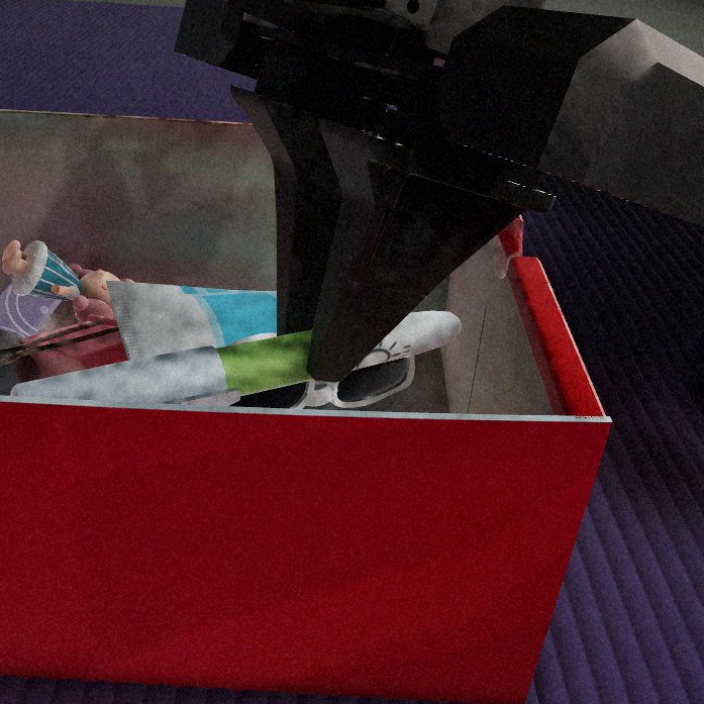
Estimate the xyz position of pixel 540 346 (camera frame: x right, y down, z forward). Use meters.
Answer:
(0.048, -0.001, 0.207)

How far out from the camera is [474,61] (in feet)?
0.493

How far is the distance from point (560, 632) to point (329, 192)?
157mm

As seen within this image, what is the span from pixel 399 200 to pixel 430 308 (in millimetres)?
184

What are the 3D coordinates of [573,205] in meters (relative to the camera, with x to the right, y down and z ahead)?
(0.160, -0.106, 0.587)

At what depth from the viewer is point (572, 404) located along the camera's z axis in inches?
7.20

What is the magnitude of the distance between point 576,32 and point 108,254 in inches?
11.20

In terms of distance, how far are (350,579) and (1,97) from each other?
682 millimetres

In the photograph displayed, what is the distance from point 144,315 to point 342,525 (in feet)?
0.436

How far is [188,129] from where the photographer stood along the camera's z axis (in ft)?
1.150

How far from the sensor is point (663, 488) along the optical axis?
0.325 metres

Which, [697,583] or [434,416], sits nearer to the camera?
[434,416]

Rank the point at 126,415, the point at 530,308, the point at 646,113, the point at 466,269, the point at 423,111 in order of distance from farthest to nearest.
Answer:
the point at 466,269 → the point at 530,308 → the point at 423,111 → the point at 126,415 → the point at 646,113

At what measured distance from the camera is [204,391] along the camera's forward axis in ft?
0.707

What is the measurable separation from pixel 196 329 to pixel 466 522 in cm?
14.6

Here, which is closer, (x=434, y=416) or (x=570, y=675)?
(x=434, y=416)

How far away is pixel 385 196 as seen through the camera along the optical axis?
194 mm

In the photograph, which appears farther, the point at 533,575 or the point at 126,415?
the point at 533,575

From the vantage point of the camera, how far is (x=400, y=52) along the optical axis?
0.691ft

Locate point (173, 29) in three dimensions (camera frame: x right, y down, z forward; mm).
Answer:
(-228, -411, 1031)

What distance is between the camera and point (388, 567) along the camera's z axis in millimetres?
202

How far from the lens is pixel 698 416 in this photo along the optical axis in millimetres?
370

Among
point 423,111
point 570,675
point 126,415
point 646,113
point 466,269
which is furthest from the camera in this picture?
point 466,269
